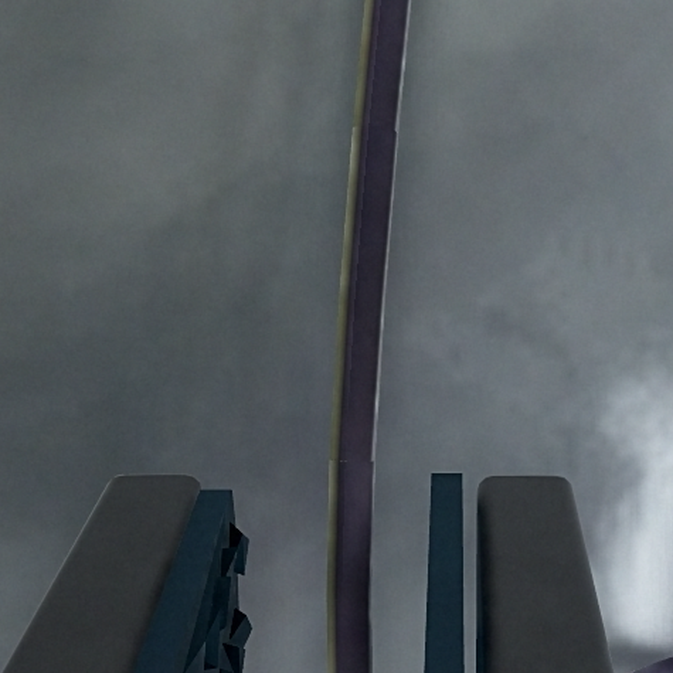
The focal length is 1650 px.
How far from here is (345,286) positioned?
0.356ft

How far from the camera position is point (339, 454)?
0.11 meters

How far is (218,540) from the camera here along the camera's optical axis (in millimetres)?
101

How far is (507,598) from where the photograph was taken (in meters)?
0.09

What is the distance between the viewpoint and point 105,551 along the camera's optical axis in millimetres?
97

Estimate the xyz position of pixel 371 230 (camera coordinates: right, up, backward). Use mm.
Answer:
(2, 7, -108)

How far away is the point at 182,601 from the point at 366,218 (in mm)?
29

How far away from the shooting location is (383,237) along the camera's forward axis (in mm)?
108

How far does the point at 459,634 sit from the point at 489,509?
0.02 m

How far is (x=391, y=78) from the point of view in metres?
0.11

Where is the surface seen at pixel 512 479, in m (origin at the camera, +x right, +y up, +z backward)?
(0.011, -0.009, -0.105)

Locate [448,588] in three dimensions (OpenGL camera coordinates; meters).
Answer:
(0.006, -0.014, -0.091)

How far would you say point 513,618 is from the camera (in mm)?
88

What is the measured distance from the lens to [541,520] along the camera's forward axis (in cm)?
9.9
